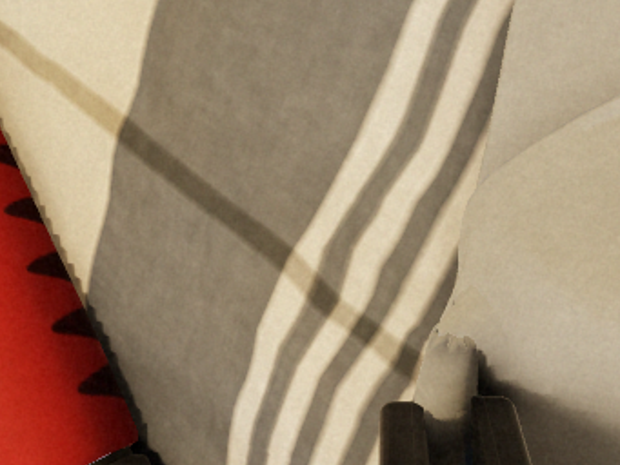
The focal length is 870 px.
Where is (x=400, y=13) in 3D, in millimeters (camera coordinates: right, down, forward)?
(17, -40, 156)

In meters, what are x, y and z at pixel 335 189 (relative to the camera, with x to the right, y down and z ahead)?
(0.005, -0.009, 0.176)

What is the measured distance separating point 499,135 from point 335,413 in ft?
0.250

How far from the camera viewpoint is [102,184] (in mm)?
227

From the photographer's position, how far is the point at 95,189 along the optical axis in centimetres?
23.0

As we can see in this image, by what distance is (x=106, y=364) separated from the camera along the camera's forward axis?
24.2 cm

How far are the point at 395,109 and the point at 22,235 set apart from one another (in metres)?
0.122

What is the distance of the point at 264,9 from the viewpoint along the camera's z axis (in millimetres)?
177

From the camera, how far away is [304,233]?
0.603ft

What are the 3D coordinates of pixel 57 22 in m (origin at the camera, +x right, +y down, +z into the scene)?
(-0.064, -0.054, 0.225)

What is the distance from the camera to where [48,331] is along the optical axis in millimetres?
232

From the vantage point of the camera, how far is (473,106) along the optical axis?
0.150 metres

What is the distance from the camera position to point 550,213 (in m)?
0.125

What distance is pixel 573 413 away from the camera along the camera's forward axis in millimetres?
129
